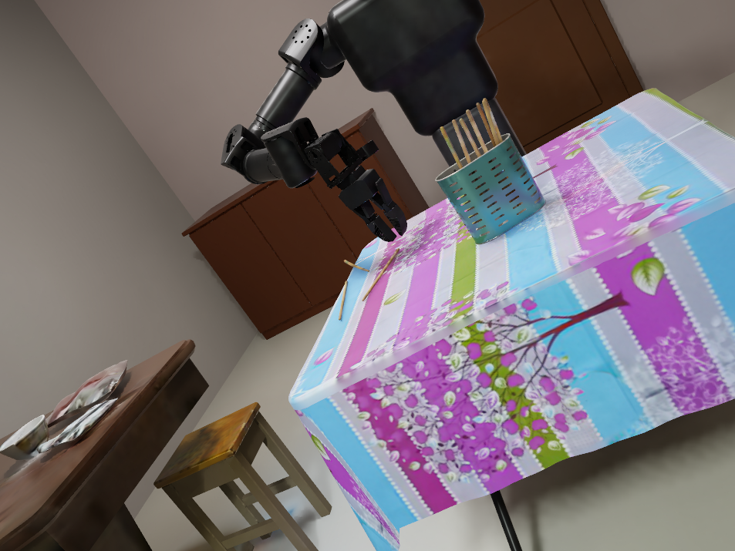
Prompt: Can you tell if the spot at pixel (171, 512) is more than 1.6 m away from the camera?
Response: yes

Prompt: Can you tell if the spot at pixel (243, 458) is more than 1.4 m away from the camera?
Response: yes

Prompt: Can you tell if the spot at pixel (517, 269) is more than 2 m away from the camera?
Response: no

